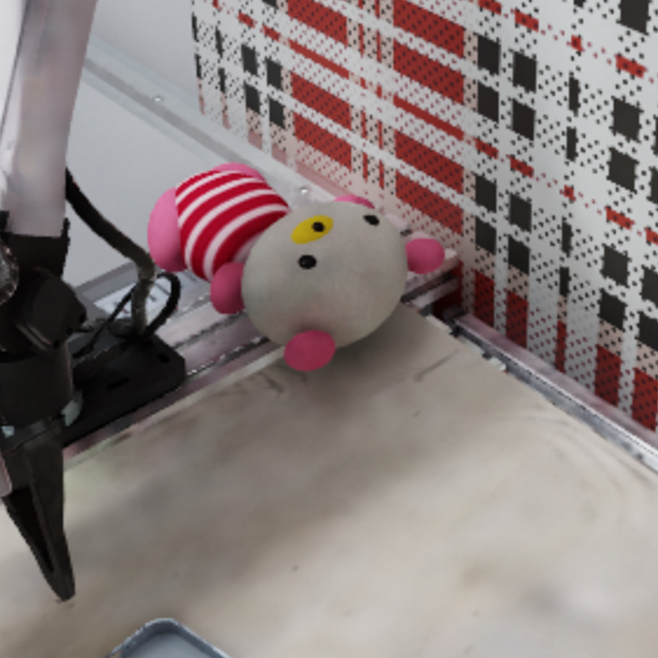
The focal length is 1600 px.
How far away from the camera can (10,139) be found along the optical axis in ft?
2.774

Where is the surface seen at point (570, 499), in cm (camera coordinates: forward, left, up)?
(90.6, -13.3, -9.4)

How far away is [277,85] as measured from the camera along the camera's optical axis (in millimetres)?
1188

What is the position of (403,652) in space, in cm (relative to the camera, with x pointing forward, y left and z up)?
(82.4, -3.7, -16.2)

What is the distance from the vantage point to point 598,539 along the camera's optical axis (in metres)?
0.882

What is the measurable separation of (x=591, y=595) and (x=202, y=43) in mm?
589

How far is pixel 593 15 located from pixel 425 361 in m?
0.242

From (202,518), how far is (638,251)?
0.299 meters

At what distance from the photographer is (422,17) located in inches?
40.03

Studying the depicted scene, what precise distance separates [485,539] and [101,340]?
0.282 m

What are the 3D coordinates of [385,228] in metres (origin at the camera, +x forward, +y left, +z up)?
(1.007, -0.035, 0.063)

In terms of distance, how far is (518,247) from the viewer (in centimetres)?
104.2

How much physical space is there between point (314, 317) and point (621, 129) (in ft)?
0.694

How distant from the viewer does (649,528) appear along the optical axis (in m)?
0.888

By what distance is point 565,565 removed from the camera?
868 mm

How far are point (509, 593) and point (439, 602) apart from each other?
0.037m

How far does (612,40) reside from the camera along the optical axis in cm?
89.5

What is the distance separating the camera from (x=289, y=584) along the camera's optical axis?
863 mm
